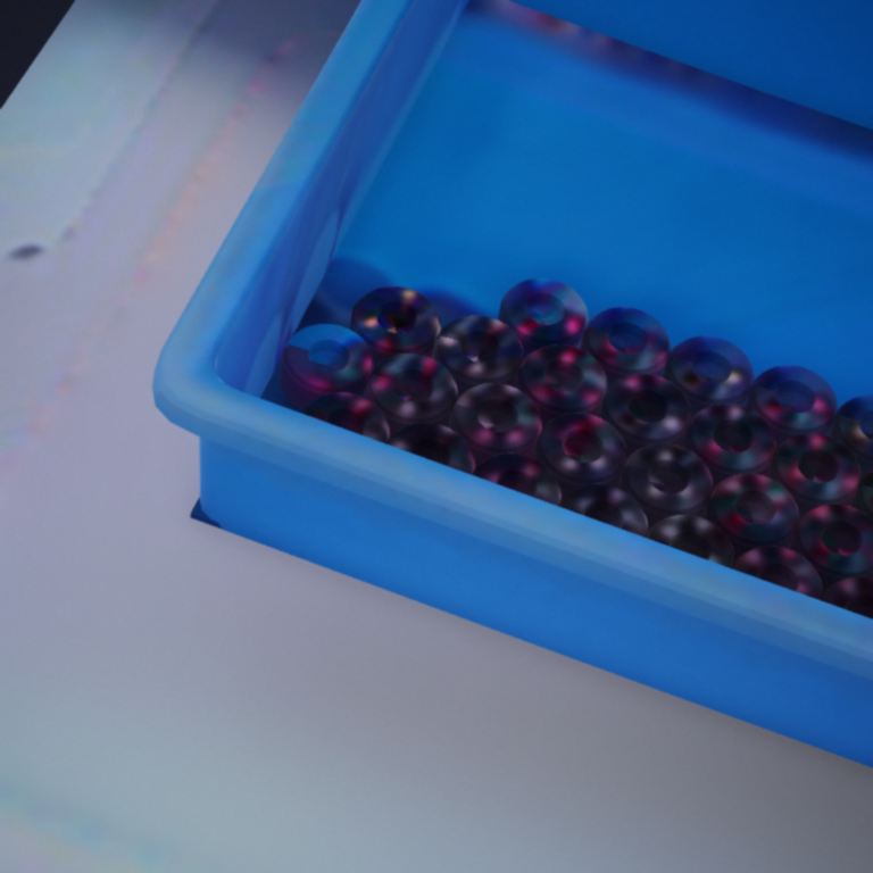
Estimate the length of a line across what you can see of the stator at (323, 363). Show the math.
True size: about 3.6 cm
Edges: (279, 373), (371, 354)
Apparent size = sqrt((371 - 279)^2 + (373 - 354)^2) = 94 px
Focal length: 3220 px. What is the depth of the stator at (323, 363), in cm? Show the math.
Distance from the camera = focal length * true size / apparent size = 3220 * 3.6 / 94 = 123.3 cm
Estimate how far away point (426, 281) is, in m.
1.290
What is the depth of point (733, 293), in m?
1.309
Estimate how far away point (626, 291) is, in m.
1.301
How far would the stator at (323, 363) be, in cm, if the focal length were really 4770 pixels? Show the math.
Distance from the camera = focal length * true size / apparent size = 4770 * 3.6 / 94 = 182.7 cm
